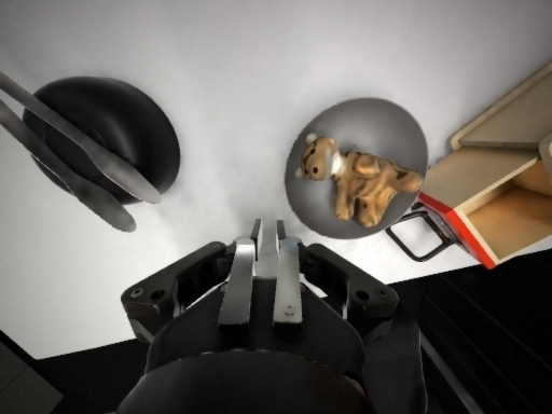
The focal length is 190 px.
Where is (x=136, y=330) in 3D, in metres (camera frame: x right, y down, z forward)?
(-0.066, 0.059, 0.089)

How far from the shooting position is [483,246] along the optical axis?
0.756ft

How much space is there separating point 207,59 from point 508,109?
0.385 m

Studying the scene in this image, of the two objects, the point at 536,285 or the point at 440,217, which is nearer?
the point at 440,217

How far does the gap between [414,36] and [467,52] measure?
0.073 m

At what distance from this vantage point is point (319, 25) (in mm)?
223

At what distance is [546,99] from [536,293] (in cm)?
86.0

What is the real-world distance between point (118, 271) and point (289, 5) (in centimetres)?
48.6

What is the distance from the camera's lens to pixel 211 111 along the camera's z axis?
0.835 feet

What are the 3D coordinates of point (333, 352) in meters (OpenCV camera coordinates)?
(0.021, 0.053, 0.069)

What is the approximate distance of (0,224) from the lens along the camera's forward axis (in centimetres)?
31.1

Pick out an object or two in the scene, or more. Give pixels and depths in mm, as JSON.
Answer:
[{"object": "black dish", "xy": [129, 125], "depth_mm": 210}, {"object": "brown striped toy tiger", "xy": [380, 189], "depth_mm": 239}]

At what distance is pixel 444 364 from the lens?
1132 millimetres

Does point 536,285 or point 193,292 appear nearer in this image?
point 193,292

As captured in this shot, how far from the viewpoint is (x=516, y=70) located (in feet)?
0.793

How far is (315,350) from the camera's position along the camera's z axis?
2.71 inches

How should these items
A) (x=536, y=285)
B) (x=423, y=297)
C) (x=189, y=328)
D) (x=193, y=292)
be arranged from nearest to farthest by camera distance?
(x=189, y=328) → (x=193, y=292) → (x=536, y=285) → (x=423, y=297)

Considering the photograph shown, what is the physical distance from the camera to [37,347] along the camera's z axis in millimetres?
420
